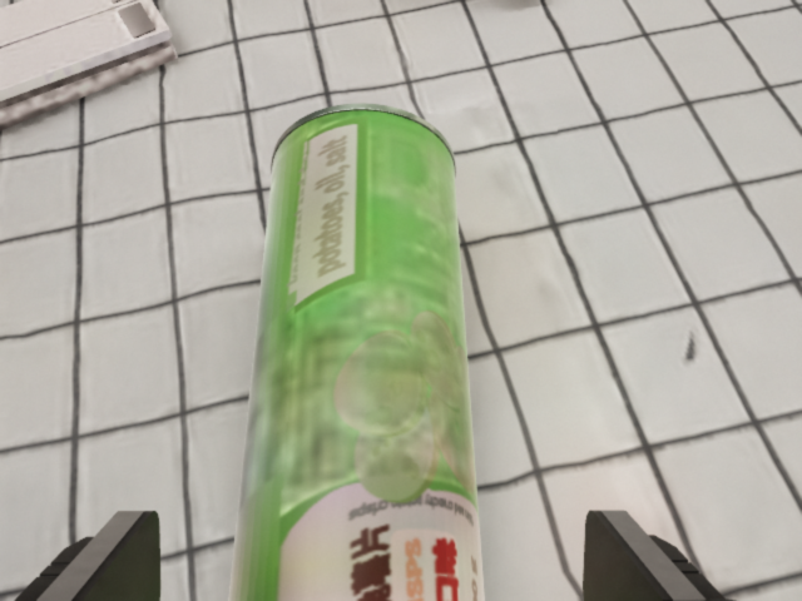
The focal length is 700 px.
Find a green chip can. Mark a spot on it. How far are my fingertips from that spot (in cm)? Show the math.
Where the fingertips would meet: at (374, 542), depth ≈ 14.6 cm
Green chip can: at (375, 353), depth ≈ 18.2 cm
Ahead = object depth - fingertip depth = 18.2 - 14.6 = 3.6 cm
Right of the fingertips ≈ -0.1 cm
Down from the fingertips ≈ -3.7 cm
Straight-line distance = sqrt(ahead^2 + right^2 + down^2) = sqrt(3.6^2 + (-0.1)^2 + (-3.7)^2) = 5.2 cm
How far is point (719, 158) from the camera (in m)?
0.29
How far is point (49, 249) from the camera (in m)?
0.29
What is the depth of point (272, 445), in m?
0.18
